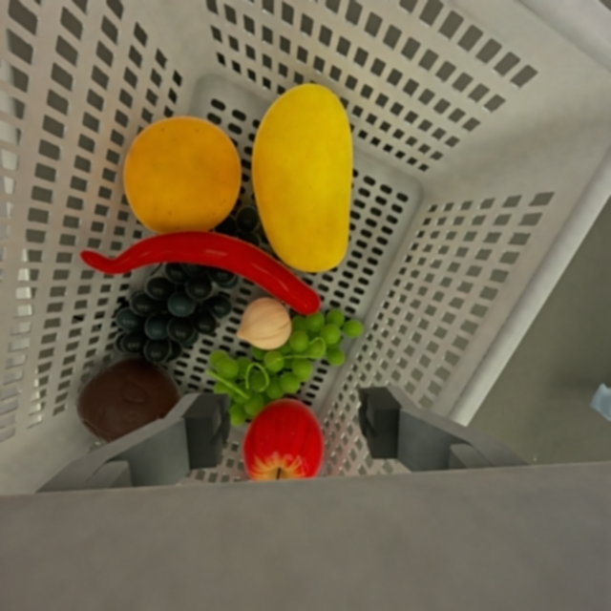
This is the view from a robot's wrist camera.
What planar nudge makes the fingers point straight at the green fake grapes @ (242,408)? 46 mm left / 66 mm down
My fingers need to get to the red fake fruit @ (269,441). Left or right, up or down, forward or back, by how much each? 19 mm left / 72 mm down / 70 mm forward
Quick one: fingertip distance to the fake onion? 85 mm
